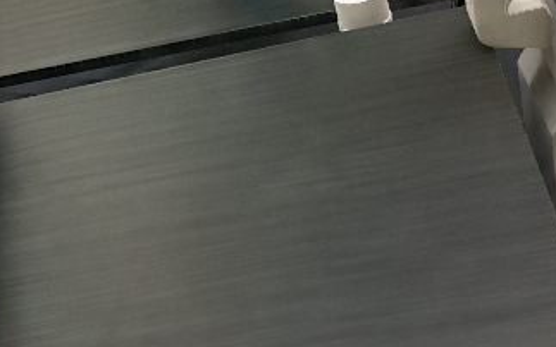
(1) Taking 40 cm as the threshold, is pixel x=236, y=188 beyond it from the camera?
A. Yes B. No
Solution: A
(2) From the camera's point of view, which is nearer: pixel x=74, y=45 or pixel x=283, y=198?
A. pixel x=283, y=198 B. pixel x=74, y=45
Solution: A
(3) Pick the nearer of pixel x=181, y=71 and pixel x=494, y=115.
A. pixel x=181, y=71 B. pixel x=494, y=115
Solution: B
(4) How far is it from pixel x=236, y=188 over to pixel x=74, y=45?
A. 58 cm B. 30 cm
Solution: B
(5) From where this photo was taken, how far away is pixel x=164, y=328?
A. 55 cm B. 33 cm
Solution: A
